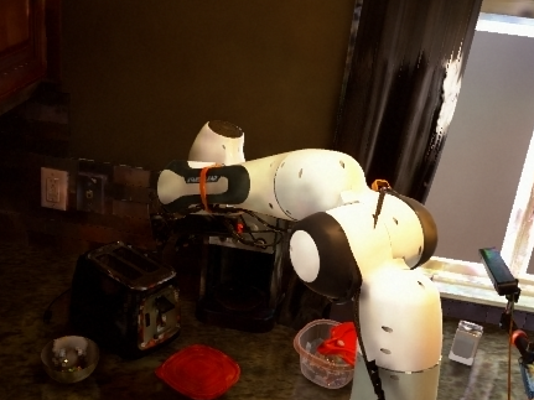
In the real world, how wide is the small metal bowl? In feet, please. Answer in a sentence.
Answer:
The width across the small metal bowl works out to 0.4 feet.
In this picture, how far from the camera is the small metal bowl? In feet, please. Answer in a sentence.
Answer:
From the viewpoint of this photo, the small metal bowl is 4.9 feet away.
